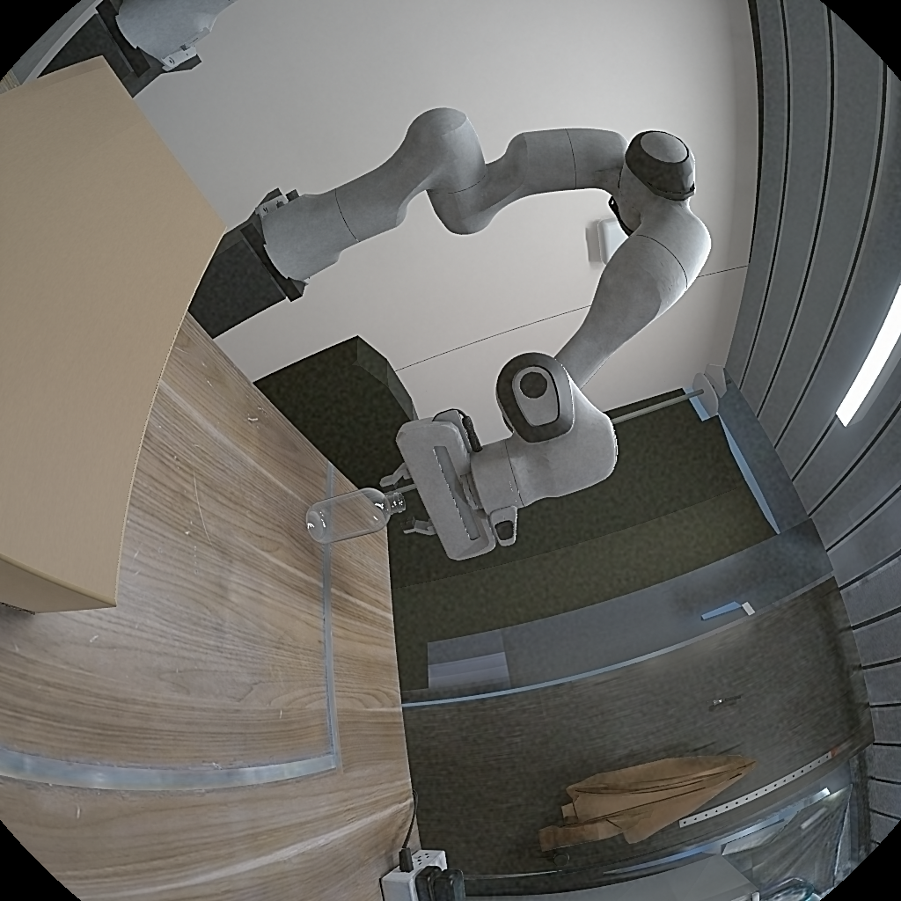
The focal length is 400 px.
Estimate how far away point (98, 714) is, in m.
0.158
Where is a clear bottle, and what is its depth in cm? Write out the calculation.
Position in the image: (365, 509)
Endpoints: (350, 491), (361, 535)
Size in pixels = √((361 - 350)² + (535 - 491)²) = 45 px
Real size ≈ 6.0 cm
Depth = focal length × real size / size in pixels = 400 × 6.0 / 45 = 53.3 cm
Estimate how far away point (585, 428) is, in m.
0.445
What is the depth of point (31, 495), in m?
0.094
